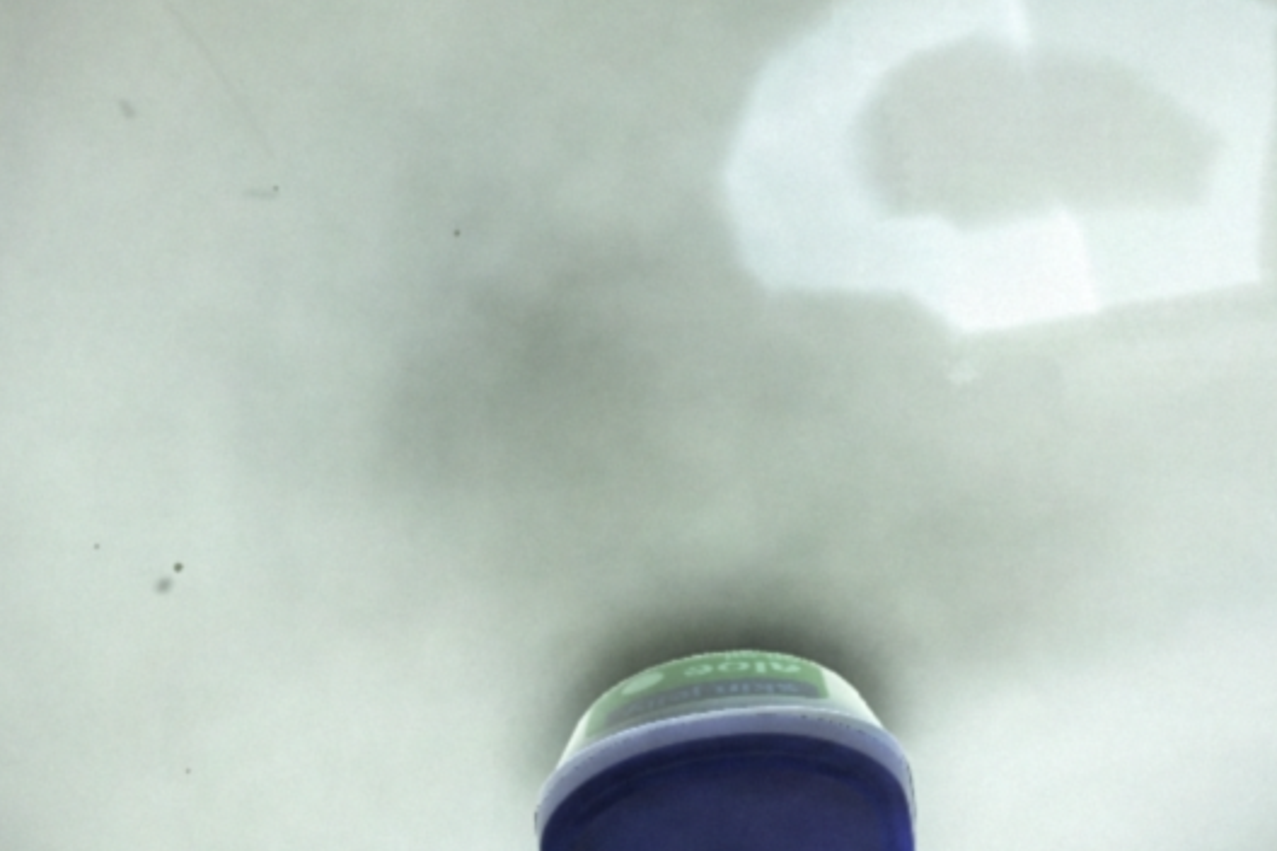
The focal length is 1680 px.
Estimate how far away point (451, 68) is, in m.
0.269
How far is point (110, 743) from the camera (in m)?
0.269
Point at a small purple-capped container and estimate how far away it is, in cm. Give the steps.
Pixel: (760, 760)
Edges: (537, 841), (913, 787)
Size in pixels = sqrt((913 - 537)^2 + (841 - 787)^2) = 380 px
True size: about 5.4 cm
Depth = focal length * true size / size in pixels = 1680 * 5.4 / 380 = 23.9 cm
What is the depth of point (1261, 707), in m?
0.290
